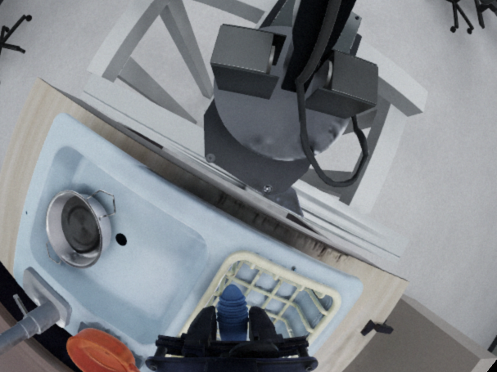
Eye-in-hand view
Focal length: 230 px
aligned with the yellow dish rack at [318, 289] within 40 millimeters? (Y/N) N.
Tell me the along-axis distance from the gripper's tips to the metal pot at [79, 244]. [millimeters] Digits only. 82
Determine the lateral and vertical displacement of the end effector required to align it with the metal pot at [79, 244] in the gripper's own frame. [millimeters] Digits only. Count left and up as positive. (205, 24)
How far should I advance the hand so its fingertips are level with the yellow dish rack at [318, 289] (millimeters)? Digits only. 27
